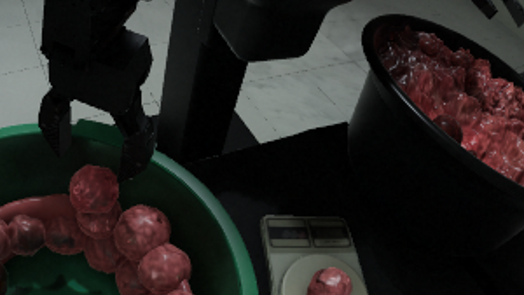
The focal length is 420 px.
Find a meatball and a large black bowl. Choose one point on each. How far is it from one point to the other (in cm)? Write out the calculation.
Meatball: at (98, 185), depth ≈ 48.6 cm
Large black bowl: at (456, 192), depth ≈ 57.8 cm
Gap in the image plane ≈ 51.5 cm
Depth gap = 57.8 − 48.6 = 9.2 cm
Total distance = √(gap in the image plane² + depth gap²) = √(51.5² + 9.2²) = 52.3 cm
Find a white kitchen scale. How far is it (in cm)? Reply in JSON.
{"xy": [287, 240], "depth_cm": 63.3}
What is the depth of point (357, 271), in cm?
61.2
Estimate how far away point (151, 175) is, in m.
0.514
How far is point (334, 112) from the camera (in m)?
2.201
